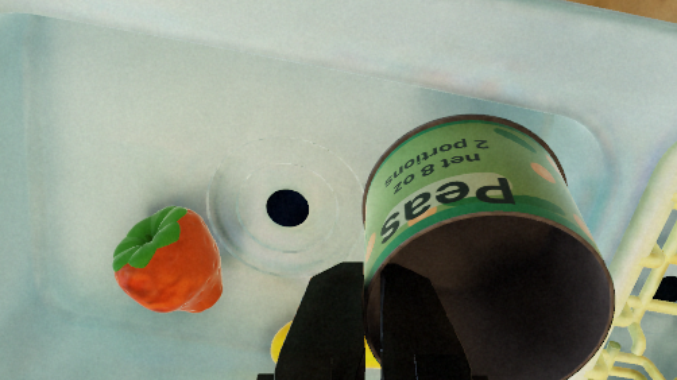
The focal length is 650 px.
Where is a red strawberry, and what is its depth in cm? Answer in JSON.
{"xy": [177, 268], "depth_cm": 24.3}
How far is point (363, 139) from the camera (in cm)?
25.9
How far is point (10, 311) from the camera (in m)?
0.271
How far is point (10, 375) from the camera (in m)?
0.263
